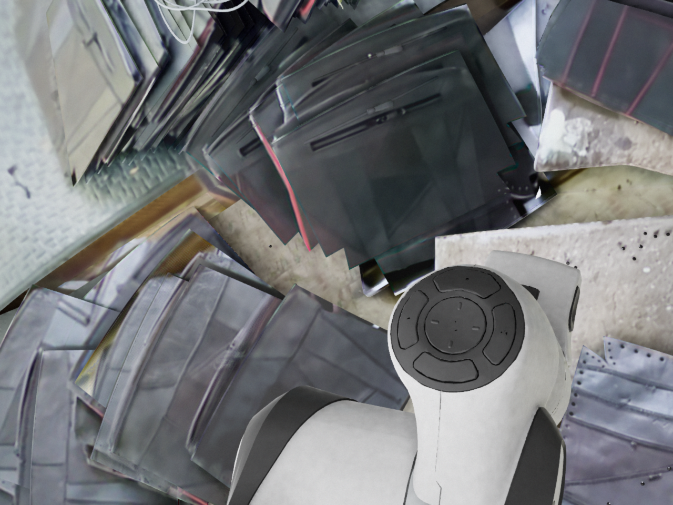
**What's the depth to the surface at 647,70? Use centimeters.**
About 90.8 cm.

**What distance separates the surface at 142,397 from the camera? Use centimeters.**
About 94.0 cm.

**Can you estimate how far the surface at 647,70 is from the surface at 142,397? Use centimeters.**
About 58.5 cm.

**What's the range from the camera to the surface at 77,411? Use centimeters.**
About 97.6 cm.

**The surface at 253,460 nearer to the lens than the surface at 611,12?**
Yes.

